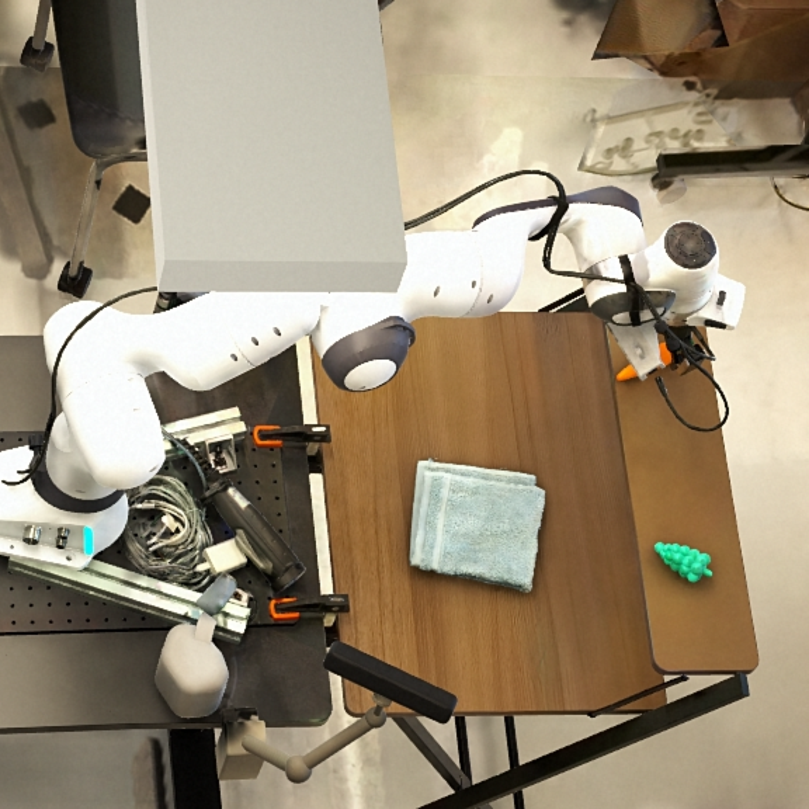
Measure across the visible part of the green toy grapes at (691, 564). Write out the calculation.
True span ~ 8.5 cm
Edges: (654, 548), (712, 573)
Span in the image = sqrt((712 - 654)**2 + (573 - 548)**2) = 63 px
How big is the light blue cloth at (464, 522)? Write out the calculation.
True span ~ 17.7 cm
Edges: (413, 515), (537, 534)
Span in the image = sqrt((537 - 413)**2 + (534 - 515)**2) = 125 px
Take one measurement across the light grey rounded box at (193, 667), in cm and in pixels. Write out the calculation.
True span ~ 19.5 cm
Edges: (181, 717), (215, 580)
Span in the image = sqrt((215 - 181)**2 + (717 - 580)**2) = 141 px
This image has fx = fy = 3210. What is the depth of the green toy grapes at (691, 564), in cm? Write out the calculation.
Distance from the camera = focal length * true span / span in the image = 3210 * 8.5 / 63 = 433.1 cm
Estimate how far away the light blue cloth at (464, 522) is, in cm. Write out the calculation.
Distance from the camera = focal length * true span / span in the image = 3210 * 17.7 / 125 = 454.5 cm
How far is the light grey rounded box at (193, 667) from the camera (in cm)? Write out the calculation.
Distance from the camera = focal length * true span / span in the image = 3210 * 19.5 / 141 = 443.9 cm
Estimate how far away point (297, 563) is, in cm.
437.5
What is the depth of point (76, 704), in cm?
429.1
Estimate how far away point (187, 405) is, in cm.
453.0
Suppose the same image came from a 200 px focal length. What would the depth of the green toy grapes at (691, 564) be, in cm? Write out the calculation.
Distance from the camera = focal length * true span / span in the image = 200 * 8.5 / 63 = 27.0 cm
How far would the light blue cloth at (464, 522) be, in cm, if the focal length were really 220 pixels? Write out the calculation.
Distance from the camera = focal length * true span / span in the image = 220 * 17.7 / 125 = 31.2 cm
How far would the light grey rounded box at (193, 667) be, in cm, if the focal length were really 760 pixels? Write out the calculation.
Distance from the camera = focal length * true span / span in the image = 760 * 19.5 / 141 = 105.1 cm
